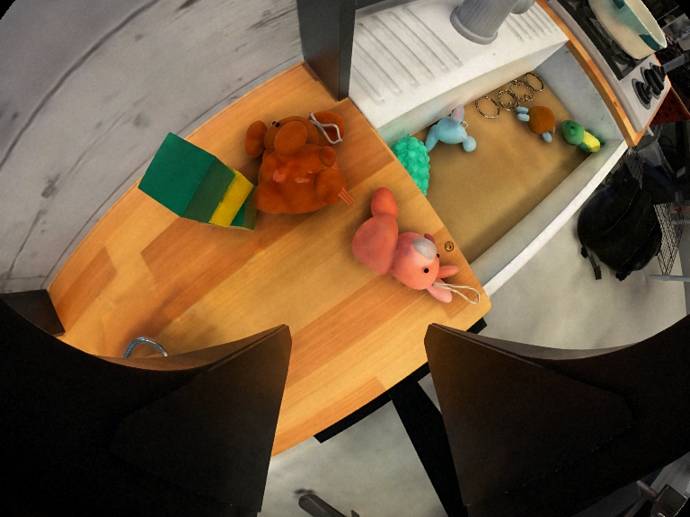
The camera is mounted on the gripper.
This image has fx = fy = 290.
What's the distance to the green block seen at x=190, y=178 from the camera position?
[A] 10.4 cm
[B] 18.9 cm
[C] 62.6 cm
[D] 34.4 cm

[A]

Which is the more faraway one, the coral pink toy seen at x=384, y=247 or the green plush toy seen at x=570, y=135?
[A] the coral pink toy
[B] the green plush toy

[B]

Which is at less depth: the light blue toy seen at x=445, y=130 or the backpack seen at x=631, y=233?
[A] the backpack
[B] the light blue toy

[B]

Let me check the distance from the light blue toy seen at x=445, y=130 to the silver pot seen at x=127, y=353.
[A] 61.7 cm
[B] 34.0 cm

[B]

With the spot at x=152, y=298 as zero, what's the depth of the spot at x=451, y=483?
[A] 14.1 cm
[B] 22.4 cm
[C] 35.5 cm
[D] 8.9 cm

[A]

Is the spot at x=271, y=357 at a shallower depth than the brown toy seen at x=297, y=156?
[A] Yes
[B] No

[A]

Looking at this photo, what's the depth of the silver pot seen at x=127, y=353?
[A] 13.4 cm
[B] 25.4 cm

[A]

